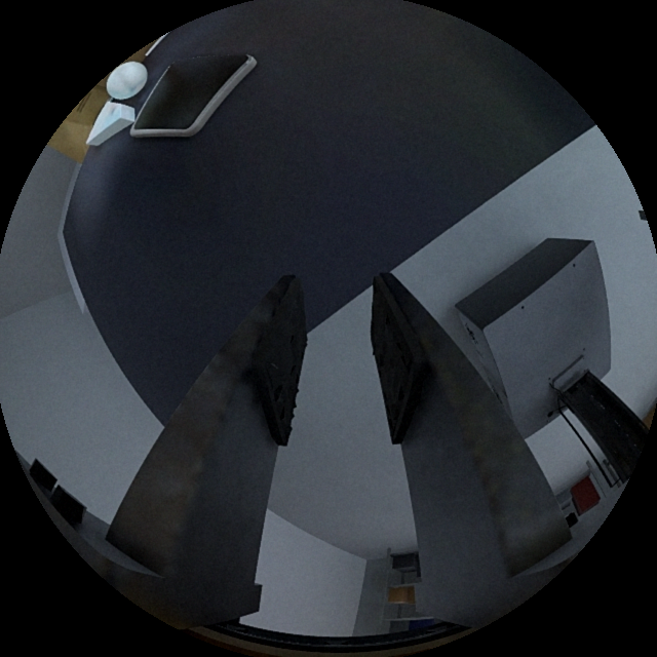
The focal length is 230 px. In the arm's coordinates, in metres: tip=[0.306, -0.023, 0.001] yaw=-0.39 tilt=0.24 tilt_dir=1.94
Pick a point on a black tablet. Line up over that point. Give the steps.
Black tablet: pixel (192, 111)
Where the gripper would land: (359, 277)
Offset right in the image ≈ -0.142 m
Offset up in the image ≈ 0.174 m
Image right, in the arm's axes = (cos(yaw), sin(yaw)) = (cos(-0.39), sin(-0.39)) = (0.925, -0.380)
Image up, in the arm's axes = (-sin(yaw), cos(yaw)) = (0.380, 0.925)
Move = offset right × image right + offset up × image up = -0.142 × (0.925, -0.380) + 0.174 × (0.380, 0.925) = (-0.065, 0.215) m
Goal = tip + move = (0.306, -0.023) + (-0.065, 0.215) = (0.241, 0.192) m
Distance to move = √((-0.065)² + 0.215²) = 0.225 m
Already lined up (within 0.02 m)? 0.225 ≥ 0.02, so no
